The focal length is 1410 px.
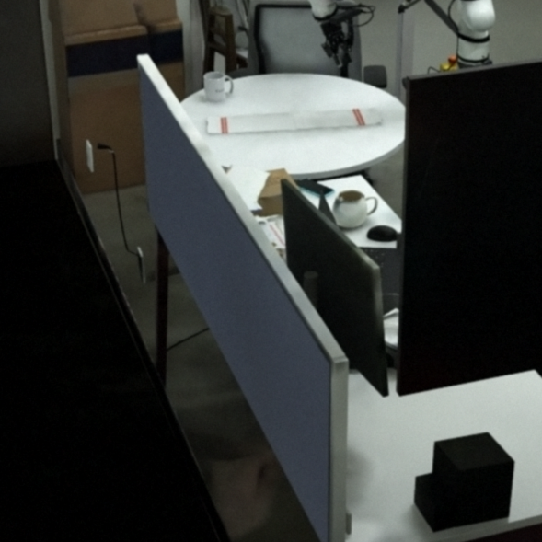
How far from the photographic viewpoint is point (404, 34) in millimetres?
7027

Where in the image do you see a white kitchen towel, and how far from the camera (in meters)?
(335,120), 5.317 meters

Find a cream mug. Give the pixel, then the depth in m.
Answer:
[344,216], 4.560 m

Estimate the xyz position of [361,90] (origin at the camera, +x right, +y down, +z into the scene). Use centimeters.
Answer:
(35.6, -71.2, 556.6)

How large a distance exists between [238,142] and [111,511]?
4.785 feet

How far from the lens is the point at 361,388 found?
3821 mm

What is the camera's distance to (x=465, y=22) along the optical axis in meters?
5.243

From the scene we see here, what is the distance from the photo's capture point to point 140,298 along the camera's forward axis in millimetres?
5653

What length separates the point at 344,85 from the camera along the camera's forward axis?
561.6 cm

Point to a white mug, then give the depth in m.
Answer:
(211, 80), 5.435 m

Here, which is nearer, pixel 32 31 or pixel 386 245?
pixel 386 245

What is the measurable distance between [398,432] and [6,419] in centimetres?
182.6

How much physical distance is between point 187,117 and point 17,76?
2.690m

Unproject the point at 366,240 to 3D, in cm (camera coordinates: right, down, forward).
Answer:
(30.7, -9.8, 452.8)

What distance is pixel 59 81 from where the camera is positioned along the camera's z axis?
634.6cm

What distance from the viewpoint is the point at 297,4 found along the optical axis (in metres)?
5.518

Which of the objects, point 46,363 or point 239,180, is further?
point 46,363

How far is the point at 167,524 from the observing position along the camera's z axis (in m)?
4.465

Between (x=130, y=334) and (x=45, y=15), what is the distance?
1785 mm

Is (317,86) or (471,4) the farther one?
(317,86)
